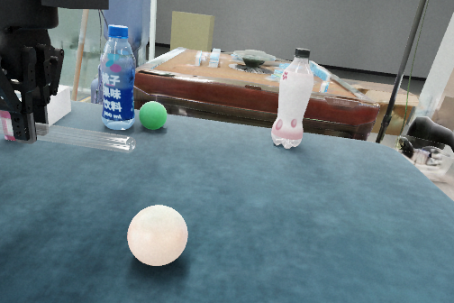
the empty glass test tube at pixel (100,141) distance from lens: 35.8 cm.
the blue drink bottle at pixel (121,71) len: 18.4 cm.
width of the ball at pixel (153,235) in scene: 6.1 cm.
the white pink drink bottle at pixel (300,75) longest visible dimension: 18.5 cm.
